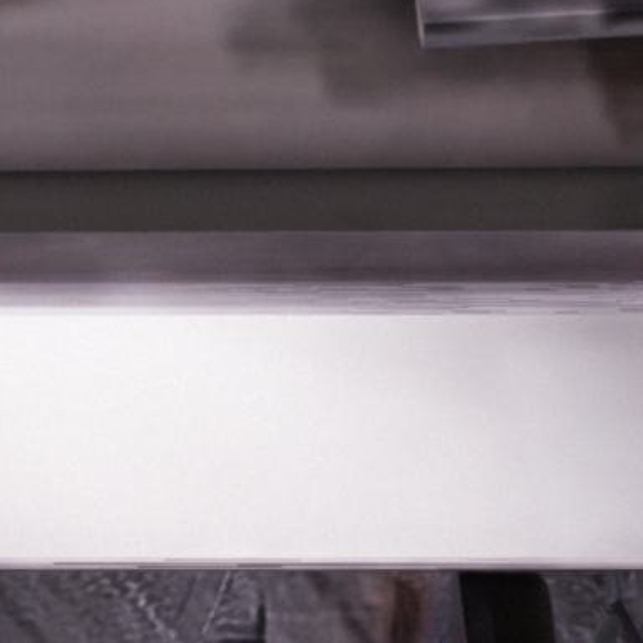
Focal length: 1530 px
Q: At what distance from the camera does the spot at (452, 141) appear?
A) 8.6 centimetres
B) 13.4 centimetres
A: B
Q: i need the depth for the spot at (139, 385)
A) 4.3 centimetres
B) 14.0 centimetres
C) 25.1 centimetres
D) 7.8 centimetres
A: D
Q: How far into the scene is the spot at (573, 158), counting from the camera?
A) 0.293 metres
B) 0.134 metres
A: B
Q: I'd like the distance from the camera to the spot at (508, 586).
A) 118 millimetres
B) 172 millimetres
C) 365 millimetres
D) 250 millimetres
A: A
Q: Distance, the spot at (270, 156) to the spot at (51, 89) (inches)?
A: 0.8 inches
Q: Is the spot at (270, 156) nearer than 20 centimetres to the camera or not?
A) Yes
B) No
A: A
